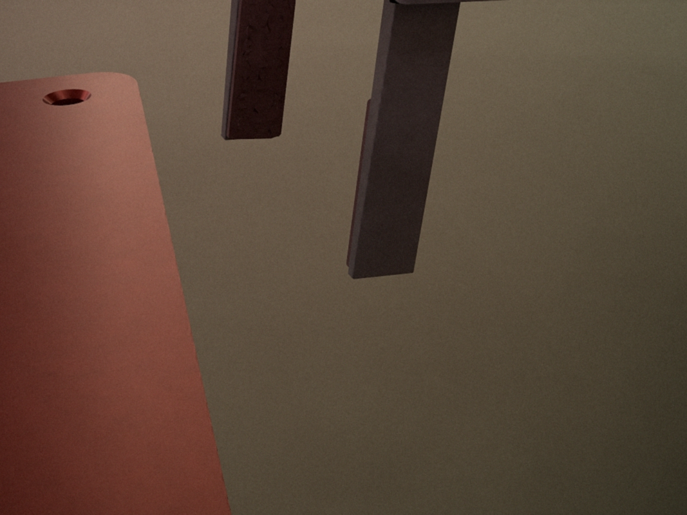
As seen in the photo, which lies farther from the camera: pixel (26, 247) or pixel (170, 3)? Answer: pixel (170, 3)
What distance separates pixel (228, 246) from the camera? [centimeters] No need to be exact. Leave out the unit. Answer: 104
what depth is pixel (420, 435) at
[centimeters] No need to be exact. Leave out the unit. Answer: 84
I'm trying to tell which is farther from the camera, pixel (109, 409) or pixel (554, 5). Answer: pixel (554, 5)
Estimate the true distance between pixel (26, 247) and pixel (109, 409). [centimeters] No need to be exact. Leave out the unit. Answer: 8
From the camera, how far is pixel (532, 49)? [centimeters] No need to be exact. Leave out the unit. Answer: 132
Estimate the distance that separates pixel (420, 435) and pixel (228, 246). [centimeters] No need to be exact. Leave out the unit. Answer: 24
